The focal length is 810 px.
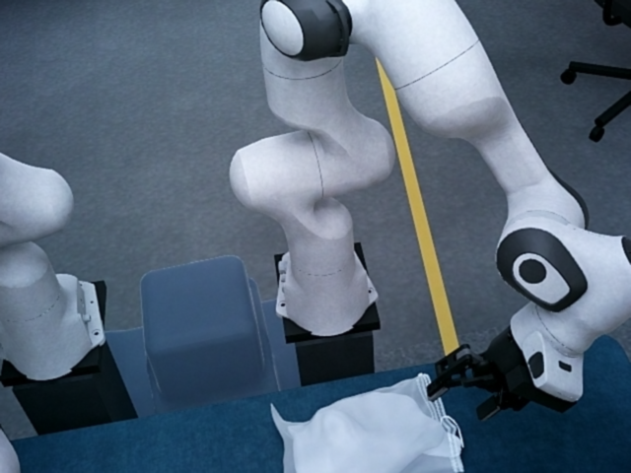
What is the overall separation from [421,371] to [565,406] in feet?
1.280

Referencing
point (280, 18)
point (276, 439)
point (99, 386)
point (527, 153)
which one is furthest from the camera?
point (99, 386)

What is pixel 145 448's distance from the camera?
1.306 meters

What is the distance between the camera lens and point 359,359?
1483mm

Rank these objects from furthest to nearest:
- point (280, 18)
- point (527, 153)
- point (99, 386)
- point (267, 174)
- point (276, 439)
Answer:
point (99, 386) > point (276, 439) > point (267, 174) > point (527, 153) > point (280, 18)

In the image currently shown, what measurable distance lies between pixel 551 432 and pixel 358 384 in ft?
1.044

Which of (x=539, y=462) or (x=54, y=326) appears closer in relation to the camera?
(x=539, y=462)

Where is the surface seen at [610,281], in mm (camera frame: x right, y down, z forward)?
(338, 51, 925)

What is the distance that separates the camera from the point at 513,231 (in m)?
0.952

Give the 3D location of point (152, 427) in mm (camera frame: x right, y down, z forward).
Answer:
(-269, 315, 1335)

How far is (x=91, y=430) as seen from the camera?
133.9 cm

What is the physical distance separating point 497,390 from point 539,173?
0.977 ft

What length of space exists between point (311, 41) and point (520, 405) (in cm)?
57.4

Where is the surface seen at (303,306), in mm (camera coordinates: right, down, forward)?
(-21, 123, 1406)

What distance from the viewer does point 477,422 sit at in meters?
1.295

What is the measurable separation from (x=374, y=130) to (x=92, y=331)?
644mm

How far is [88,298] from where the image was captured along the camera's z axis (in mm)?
1520

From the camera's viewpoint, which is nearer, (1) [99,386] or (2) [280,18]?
(2) [280,18]

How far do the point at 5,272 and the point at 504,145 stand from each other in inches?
30.55

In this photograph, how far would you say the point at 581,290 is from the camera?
3.060 feet

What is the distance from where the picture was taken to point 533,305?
1004 millimetres

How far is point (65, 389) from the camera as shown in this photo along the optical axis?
1430mm

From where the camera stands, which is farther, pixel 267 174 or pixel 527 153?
pixel 267 174
